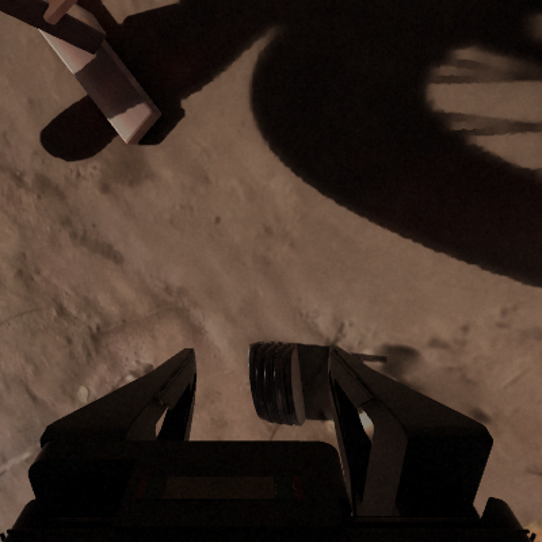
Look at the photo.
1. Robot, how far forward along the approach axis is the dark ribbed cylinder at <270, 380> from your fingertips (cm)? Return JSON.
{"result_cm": 9.8}
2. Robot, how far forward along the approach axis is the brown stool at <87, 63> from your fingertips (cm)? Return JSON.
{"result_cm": 20.8}
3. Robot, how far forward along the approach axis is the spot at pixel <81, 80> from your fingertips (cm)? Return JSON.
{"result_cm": 20.9}
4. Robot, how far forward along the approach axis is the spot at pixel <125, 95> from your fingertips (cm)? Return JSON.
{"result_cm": 19.3}
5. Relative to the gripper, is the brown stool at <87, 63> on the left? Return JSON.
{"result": true}
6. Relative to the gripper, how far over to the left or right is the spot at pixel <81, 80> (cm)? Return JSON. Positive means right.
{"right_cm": -14.9}
